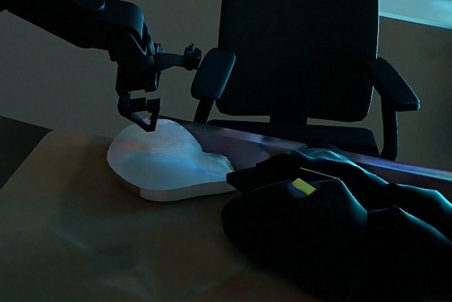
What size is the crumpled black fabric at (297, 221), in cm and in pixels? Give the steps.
True size ≈ 21.8 cm
Opposite edges: (244, 193), (367, 259)
Size in the image = √((367 - 244)² + (259 - 193)²) = 140 px
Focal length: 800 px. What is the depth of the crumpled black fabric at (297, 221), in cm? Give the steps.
Depth = focal length · true size / size in the image = 800 · 21.8 / 140 = 124.6 cm
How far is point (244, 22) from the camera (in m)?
1.908
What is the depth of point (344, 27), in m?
1.911
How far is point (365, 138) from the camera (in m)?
1.979
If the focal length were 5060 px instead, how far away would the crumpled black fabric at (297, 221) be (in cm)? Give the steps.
Depth = focal length · true size / size in the image = 5060 · 21.8 / 140 = 787.9 cm
